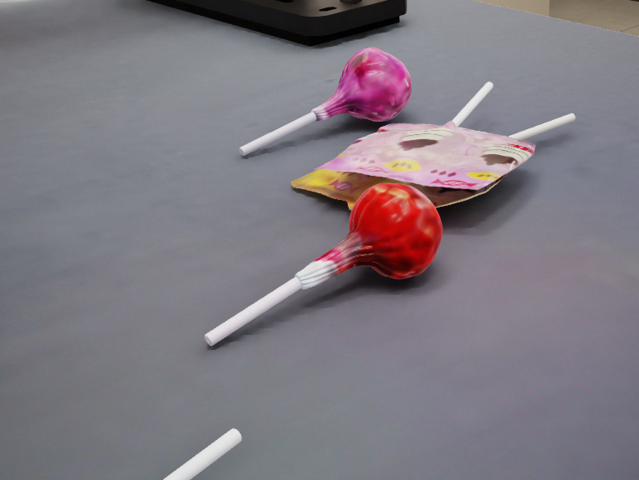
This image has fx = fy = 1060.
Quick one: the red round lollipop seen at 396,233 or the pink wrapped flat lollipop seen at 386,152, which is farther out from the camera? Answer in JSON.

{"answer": "pink wrapped flat lollipop"}

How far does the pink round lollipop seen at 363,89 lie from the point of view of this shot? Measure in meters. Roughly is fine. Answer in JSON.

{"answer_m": 0.42}

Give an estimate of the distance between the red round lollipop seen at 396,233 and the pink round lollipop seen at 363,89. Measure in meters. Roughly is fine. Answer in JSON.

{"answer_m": 0.14}

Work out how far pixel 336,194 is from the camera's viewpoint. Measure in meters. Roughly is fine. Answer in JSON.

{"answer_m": 0.36}

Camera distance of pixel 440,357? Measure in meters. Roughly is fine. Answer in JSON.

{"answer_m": 0.27}

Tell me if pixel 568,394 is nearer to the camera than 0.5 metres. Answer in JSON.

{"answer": true}

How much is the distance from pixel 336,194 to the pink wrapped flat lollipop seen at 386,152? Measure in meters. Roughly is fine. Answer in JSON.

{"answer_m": 0.02}

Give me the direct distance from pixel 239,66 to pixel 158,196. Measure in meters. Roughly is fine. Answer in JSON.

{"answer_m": 0.16}

